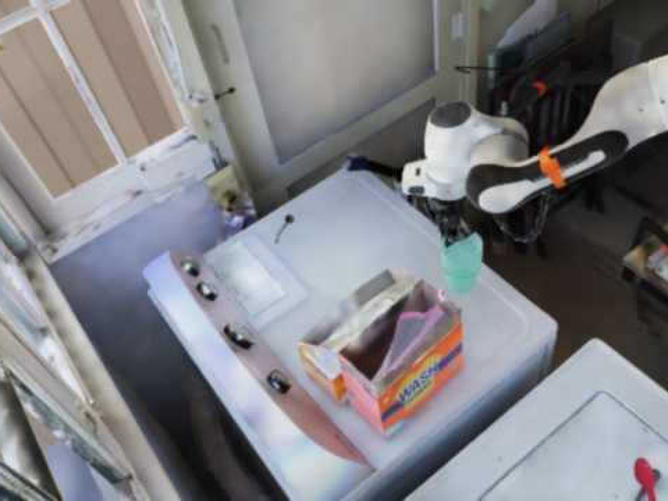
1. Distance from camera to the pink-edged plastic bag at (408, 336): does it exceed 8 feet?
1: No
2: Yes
1
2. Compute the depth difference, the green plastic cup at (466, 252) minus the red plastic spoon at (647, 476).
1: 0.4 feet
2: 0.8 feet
2
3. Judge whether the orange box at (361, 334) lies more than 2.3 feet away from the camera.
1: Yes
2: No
1
